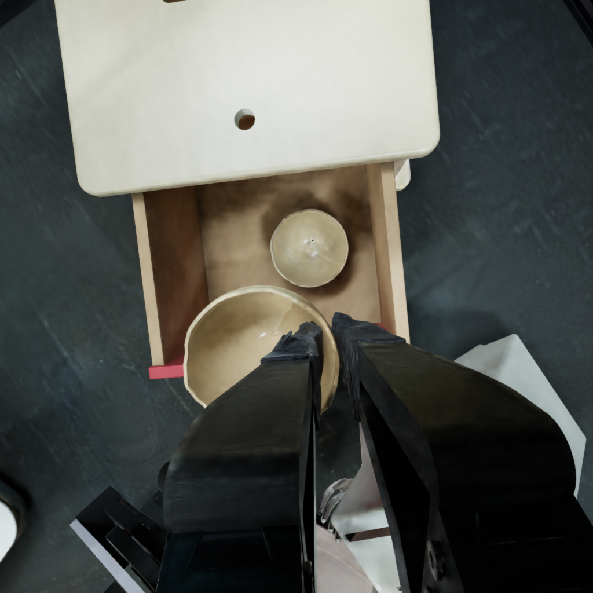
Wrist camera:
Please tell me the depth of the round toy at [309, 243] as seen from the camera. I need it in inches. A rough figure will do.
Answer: 12
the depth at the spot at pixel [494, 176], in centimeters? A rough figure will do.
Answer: 30
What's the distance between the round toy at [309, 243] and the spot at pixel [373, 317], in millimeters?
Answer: 59
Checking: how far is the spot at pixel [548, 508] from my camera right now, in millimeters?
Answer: 68
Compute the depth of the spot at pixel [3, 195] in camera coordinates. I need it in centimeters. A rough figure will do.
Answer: 33
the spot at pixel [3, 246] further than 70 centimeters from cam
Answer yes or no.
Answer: No
